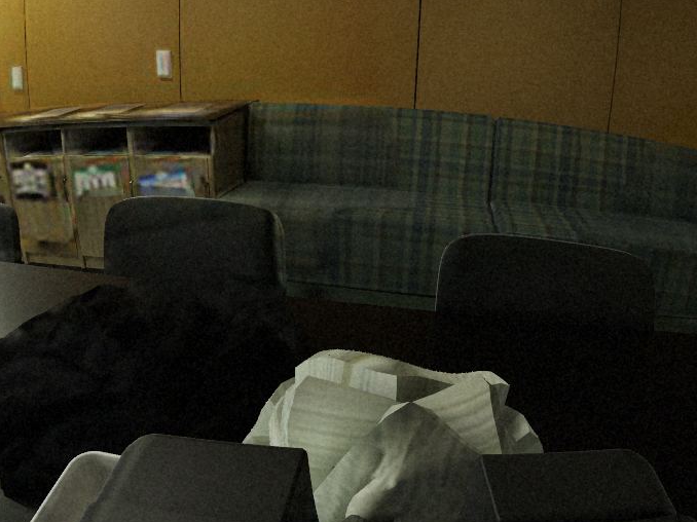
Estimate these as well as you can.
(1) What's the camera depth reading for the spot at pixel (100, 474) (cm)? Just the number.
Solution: 37.2
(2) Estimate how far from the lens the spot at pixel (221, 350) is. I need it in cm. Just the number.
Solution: 71.0
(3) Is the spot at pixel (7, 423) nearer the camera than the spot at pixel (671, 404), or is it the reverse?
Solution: spot at pixel (7, 423)
